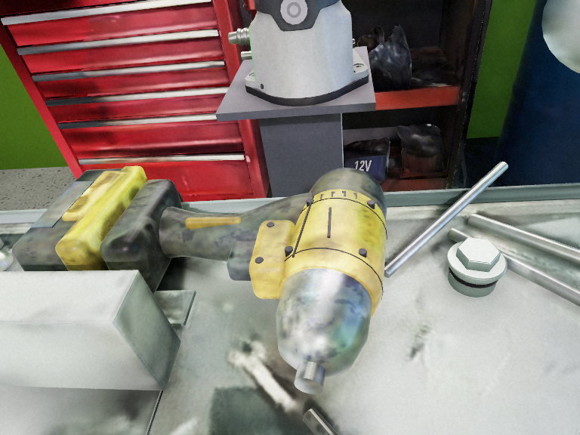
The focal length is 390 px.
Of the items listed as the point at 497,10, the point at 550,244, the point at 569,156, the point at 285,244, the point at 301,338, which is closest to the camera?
the point at 301,338

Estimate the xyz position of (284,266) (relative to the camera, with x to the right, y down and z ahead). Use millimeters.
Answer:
(-4, 32, 260)

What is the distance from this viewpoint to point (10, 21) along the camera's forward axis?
108.6cm

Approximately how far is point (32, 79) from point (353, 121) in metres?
1.19

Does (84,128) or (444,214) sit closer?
(444,214)

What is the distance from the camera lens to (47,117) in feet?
4.21

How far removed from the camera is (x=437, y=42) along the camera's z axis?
1.48 metres

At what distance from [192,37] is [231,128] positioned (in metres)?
0.29

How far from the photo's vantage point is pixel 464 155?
156.6cm

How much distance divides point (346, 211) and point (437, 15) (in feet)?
4.75

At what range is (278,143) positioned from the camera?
0.65 meters

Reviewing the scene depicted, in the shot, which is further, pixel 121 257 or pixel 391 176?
pixel 391 176

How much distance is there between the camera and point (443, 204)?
14.78 inches

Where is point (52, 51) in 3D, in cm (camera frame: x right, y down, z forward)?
(-68.0, -47.5, 113.0)

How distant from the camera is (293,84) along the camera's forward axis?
54.2 cm

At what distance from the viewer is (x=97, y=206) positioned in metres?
0.31

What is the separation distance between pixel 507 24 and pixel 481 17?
504mm
